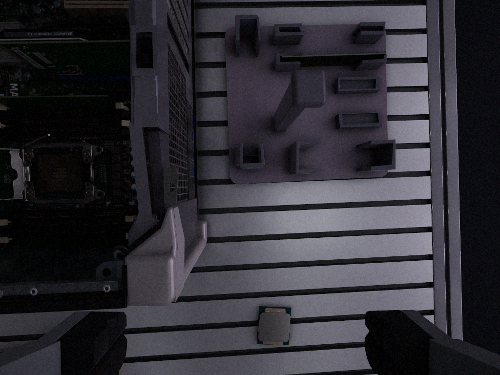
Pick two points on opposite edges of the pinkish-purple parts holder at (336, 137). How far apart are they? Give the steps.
True size ≈ 22.2 cm
Edges: (227, 99), (386, 94)
Size in the image = √((386 − 227)² + (99 − 94)²) = 159 px
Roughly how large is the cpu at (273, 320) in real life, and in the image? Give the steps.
True size ≈ 5.3 cm
Edges: (272, 344), (275, 306)
Size in the image = √((275 − 272)² + (344 − 306)²) = 38 px
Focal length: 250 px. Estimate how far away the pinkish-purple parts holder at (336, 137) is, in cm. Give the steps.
Depth = focal length × true size / size in the image = 250 × 22.2 / 159 = 34.9 cm
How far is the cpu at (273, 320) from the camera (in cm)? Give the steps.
Depth = focal length × true size / size in the image = 250 × 5.3 / 38 = 34.9 cm
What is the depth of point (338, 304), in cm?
35.7
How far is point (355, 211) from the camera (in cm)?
35.5
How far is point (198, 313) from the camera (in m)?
0.349
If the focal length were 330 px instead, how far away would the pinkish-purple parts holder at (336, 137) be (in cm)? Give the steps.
Depth = focal length × true size / size in the image = 330 × 22.2 / 159 = 46.1 cm
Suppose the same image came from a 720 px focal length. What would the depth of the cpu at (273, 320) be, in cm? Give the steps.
Depth = focal length × true size / size in the image = 720 × 5.3 / 38 = 100.4 cm
